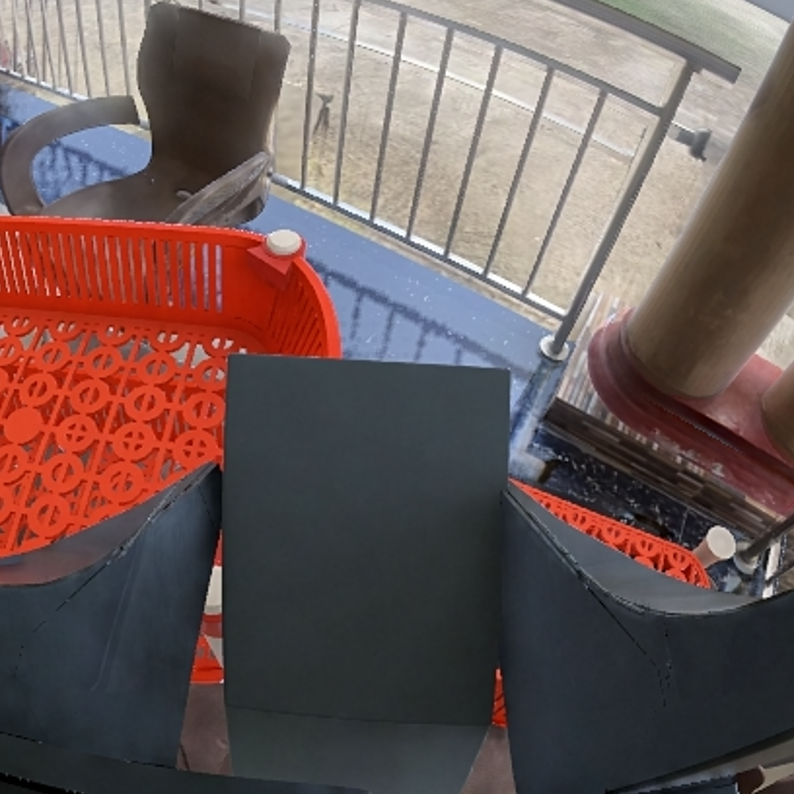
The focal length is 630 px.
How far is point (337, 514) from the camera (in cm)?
13.1
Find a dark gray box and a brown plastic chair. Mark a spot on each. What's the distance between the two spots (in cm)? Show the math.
Dark gray box: at (386, 715), depth ≈ 12.2 cm
Brown plastic chair: at (203, 109), depth ≈ 117.7 cm
Offset in the image plane ≈ 75.3 cm
Depth offset = 117.7 - 12.2 = 105.5 cm
Total distance = √(offset in the image plane² + depth offset²) = √(75.3² + 105.5²) = 129.6 cm
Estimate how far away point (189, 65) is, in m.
1.109
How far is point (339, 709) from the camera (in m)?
0.122
